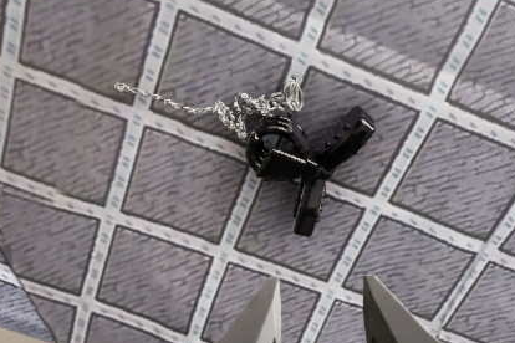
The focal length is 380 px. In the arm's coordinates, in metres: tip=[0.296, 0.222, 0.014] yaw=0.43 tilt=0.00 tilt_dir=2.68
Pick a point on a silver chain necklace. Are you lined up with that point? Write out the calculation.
Silver chain necklace: pixel (263, 100)
Going straight down, the gripper lands at: (318, 226)
Error right in the picture ≈ -0.016 m
Error up in the picture ≈ 0.049 m
Picture right, in the arm's axes = (cos(yaw), sin(yaw)) = (cos(0.43), sin(0.43)) = (0.909, 0.417)
Picture up, in the arm's axes = (-sin(yaw), cos(yaw)) = (-0.417, 0.909)
Move = error right · picture right + error up · picture up = -0.016 · (0.909, 0.417) + 0.049 · (-0.417, 0.909) = (-0.035, 0.038) m
Goal = tip + move = (0.296, 0.222) + (-0.035, 0.038) = (0.261, 0.260) m
Distance to move = √((-0.035)² + 0.038²) = 0.052 m
Lined up (within 0.02 m)? 0.052 ≥ 0.02, so no
